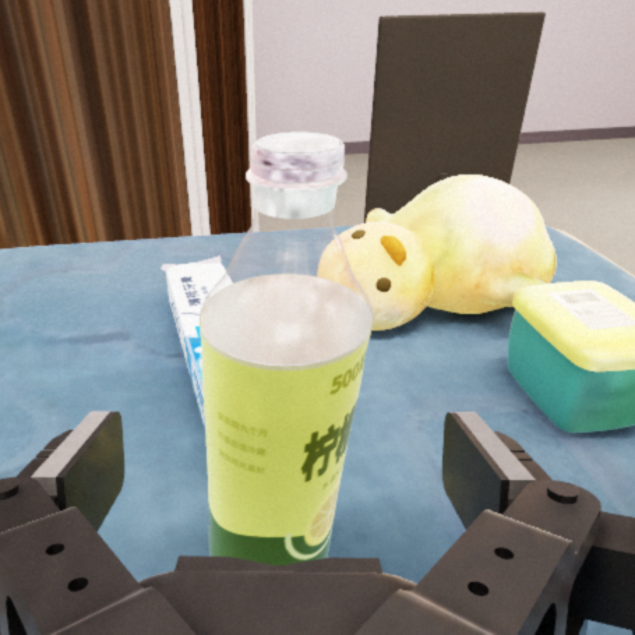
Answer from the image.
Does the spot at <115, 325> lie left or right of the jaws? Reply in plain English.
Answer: Left, judging by the image.
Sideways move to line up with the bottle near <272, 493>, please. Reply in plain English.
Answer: 0.4 cm to the left, approximately.
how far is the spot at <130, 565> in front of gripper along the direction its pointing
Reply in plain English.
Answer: Approximately 10.4 cm.
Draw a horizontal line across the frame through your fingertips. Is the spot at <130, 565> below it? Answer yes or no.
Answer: Yes.
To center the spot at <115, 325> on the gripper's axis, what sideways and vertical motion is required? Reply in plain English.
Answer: In the gripper's own frame, pointing the fingers straight at the spot at <115, 325> calls for a shift of 14.8 cm to the left and 4.5 cm down.
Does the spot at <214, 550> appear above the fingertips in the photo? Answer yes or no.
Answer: No.
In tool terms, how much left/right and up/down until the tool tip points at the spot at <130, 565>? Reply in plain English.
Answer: Move 7.8 cm to the left and 11.9 cm down.
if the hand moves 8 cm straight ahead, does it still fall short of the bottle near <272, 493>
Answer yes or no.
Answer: no
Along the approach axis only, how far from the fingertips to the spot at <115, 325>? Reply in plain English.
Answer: 31.6 cm along the approach axis.
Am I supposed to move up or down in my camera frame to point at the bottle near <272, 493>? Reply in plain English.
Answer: Needs to go down.
